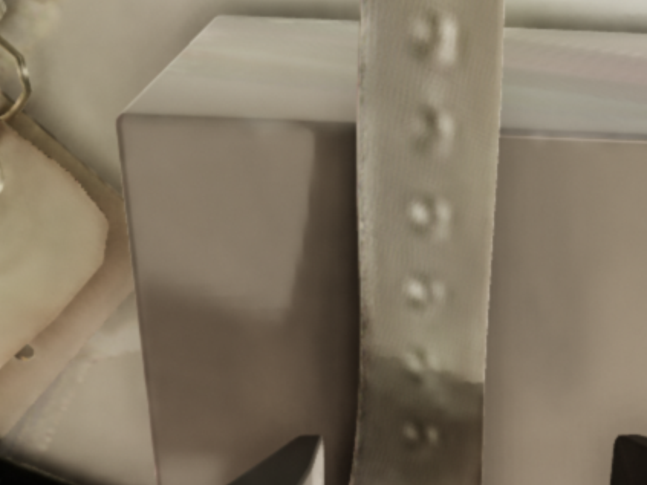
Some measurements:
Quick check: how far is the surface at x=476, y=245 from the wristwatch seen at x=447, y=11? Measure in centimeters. 2.5 cm
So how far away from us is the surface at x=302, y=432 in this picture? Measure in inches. 3.7 in
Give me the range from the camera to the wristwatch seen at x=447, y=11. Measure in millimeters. 66 mm
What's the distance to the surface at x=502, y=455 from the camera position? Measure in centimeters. 9.5 cm
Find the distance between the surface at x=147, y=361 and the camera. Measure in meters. 0.090 m
